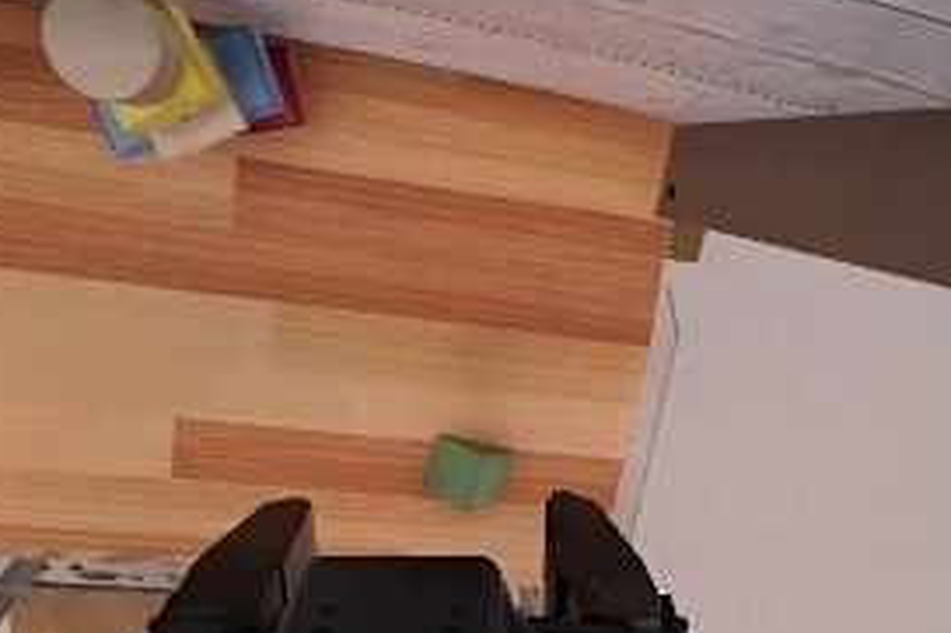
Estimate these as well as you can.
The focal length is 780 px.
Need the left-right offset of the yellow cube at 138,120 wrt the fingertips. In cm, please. My estimate is 9 centimetres to the left.
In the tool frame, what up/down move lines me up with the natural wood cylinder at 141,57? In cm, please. Move 10 centimetres up.
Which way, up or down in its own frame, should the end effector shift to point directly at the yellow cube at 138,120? Move the gripper up.
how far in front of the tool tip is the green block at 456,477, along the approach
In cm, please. 17 centimetres along the approach axis.
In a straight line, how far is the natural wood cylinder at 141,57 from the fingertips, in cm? Distance is 14 centimetres.
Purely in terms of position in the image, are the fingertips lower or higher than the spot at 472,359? The fingertips are lower in the image.
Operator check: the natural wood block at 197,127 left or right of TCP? Pretty sure it's left.
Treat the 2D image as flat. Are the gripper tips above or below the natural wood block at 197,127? In the 2D image, the gripper tips are below the natural wood block at 197,127.
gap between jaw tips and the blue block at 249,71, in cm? Approximately 18 centimetres.
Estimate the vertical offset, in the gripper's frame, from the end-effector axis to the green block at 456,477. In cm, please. It's 8 centimetres down.
